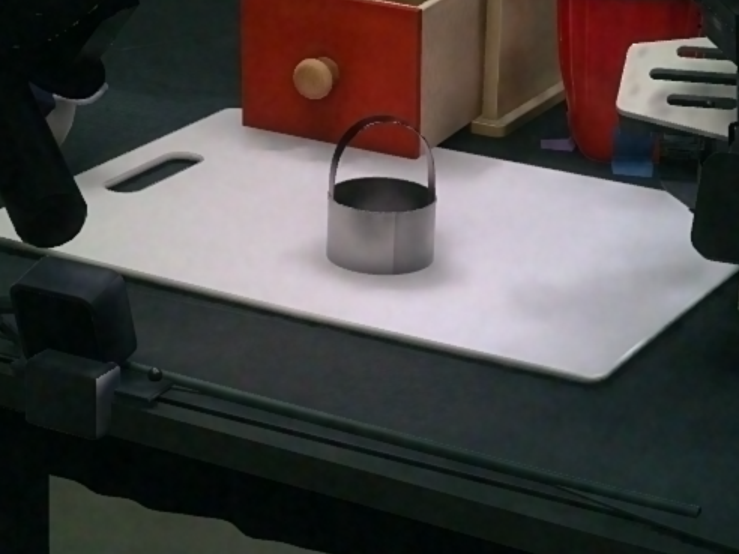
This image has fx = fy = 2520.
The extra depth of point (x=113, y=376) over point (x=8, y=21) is 1 foot.
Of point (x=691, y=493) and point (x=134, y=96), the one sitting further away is point (x=134, y=96).
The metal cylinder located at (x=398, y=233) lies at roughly 4 feet from the camera.
